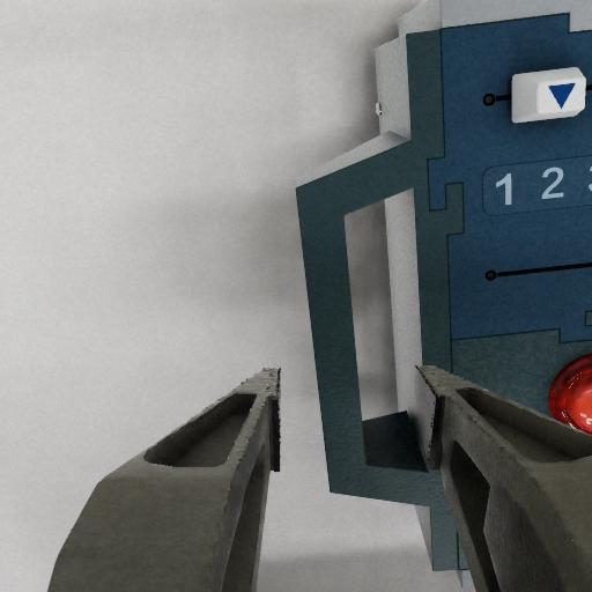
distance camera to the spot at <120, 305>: 292 millimetres
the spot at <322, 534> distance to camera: 336 millimetres
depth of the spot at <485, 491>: 120 millimetres
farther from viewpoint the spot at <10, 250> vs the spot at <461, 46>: the spot at <10, 250>
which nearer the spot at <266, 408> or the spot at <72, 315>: the spot at <266, 408>
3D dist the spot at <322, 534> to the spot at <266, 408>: 241 millimetres
